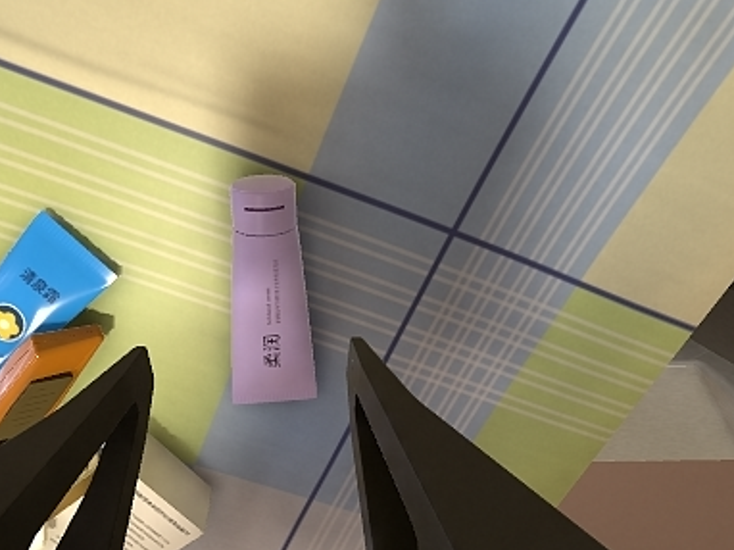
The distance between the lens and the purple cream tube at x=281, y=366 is 23.2 cm.
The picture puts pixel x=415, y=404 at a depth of 9.0 cm.
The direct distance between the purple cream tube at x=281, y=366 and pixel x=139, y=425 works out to 12.5 cm.
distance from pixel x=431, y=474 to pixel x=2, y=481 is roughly 6.5 cm
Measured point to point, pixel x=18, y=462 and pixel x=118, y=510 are 3.8 cm apart.
